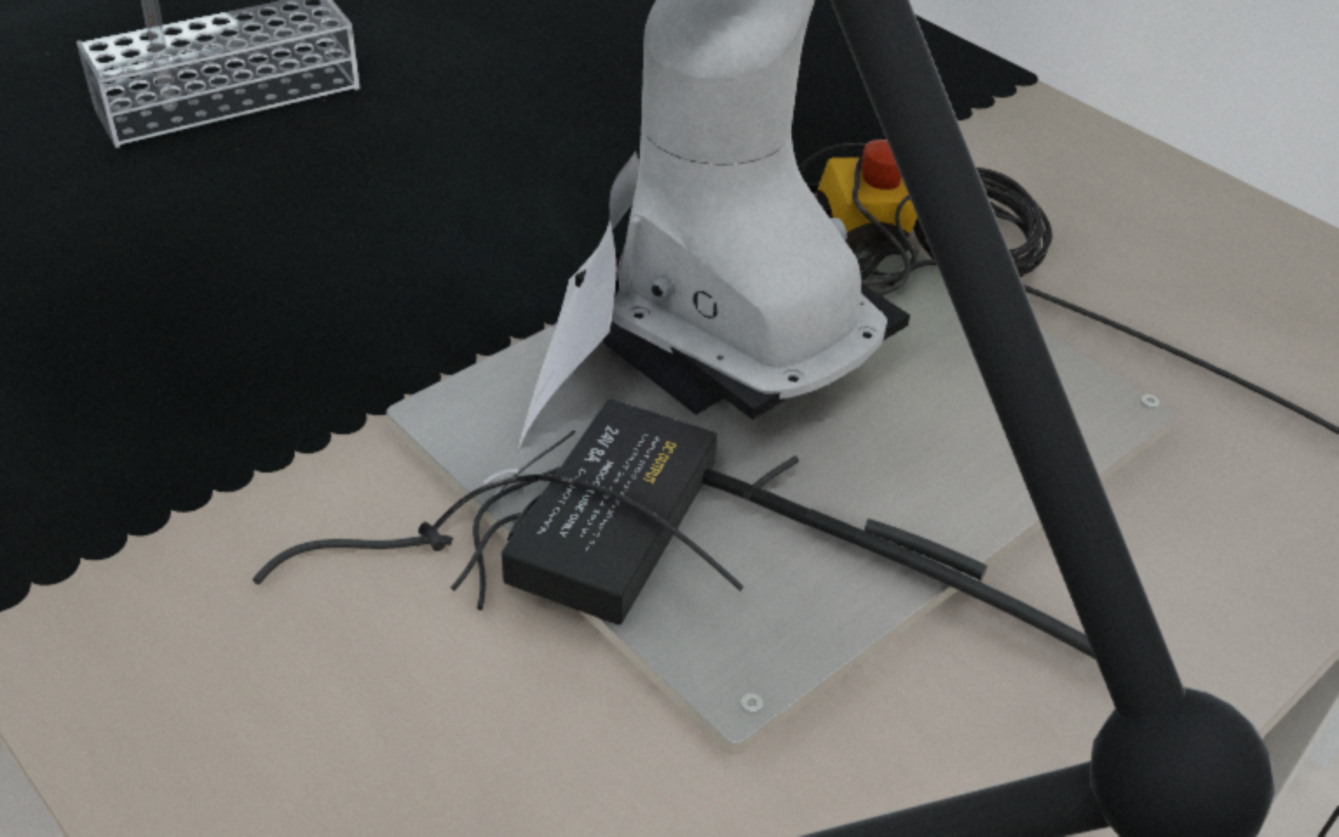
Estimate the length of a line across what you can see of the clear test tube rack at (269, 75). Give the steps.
Real span ≈ 26.0 cm
Edge pixels: (90, 96), (351, 31)
Span in pixels = √((351 - 90)² + (96 - 31)²) = 269 px
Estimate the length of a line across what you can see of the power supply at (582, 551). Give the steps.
Real span ≈ 9.5 cm
Edge pixels: (521, 521), (645, 583)
Span in pixels = √((645 - 521)² + (583 - 521)²) = 139 px
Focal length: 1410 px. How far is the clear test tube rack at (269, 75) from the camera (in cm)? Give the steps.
Distance = focal length × real span / span in pixels = 1410 × 26.0 / 269 = 136.3 cm
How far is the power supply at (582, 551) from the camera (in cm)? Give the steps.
Distance = focal length × real span / span in pixels = 1410 × 9.5 / 139 = 96.4 cm
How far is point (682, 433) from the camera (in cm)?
103.8
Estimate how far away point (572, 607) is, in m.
0.953
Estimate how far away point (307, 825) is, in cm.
84.5
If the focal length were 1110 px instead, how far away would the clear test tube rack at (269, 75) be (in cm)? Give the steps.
Distance = focal length × real span / span in pixels = 1110 × 26.0 / 269 = 107.3 cm
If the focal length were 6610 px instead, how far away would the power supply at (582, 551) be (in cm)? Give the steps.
Distance = focal length × real span / span in pixels = 6610 × 9.5 / 139 = 451.8 cm
